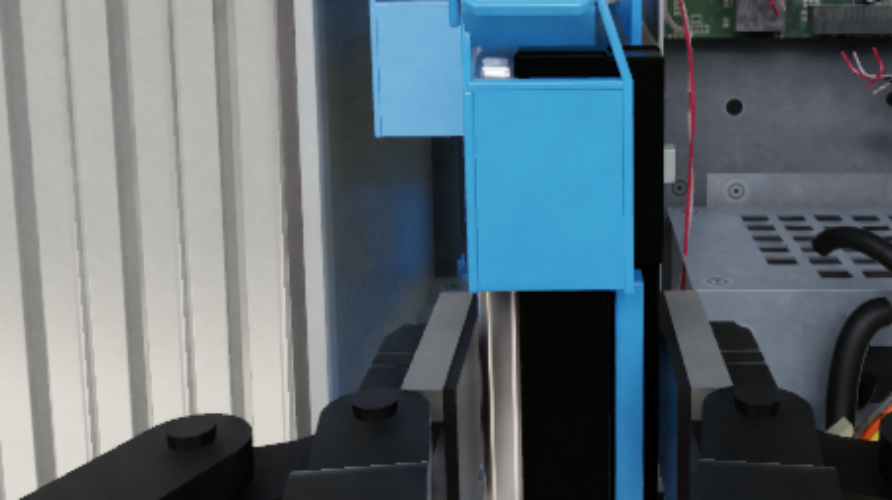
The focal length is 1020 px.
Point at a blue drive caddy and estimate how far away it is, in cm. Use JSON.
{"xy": [601, 164], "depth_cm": 12.6}
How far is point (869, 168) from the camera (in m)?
0.36
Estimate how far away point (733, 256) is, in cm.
30.4
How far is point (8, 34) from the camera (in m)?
0.38
